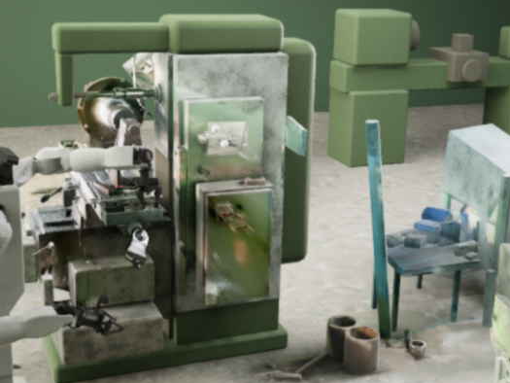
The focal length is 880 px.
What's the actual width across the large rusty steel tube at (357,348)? 0.18 m.
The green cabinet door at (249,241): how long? 0.55 m.
